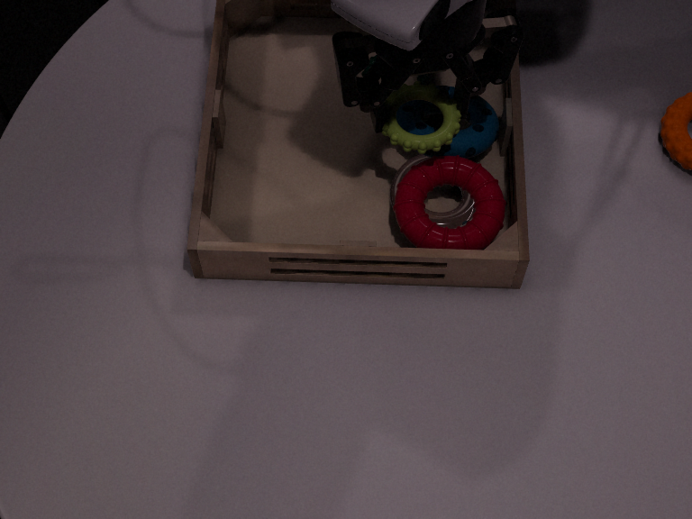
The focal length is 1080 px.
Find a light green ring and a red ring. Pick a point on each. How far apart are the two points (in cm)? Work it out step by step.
Light green ring: at (432, 140), depth ≈ 86.1 cm
Red ring: at (414, 216), depth ≈ 88.3 cm
Difference across the image ≈ 6.2 cm
Depth difference = 88.3 - 86.1 = 2.2 cm
Distance = √(difference across the image² + depth difference²) = √(6.2² + 2.2²) = 6.6 cm
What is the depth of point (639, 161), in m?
0.972
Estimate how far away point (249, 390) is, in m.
0.865
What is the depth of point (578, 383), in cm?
86.9
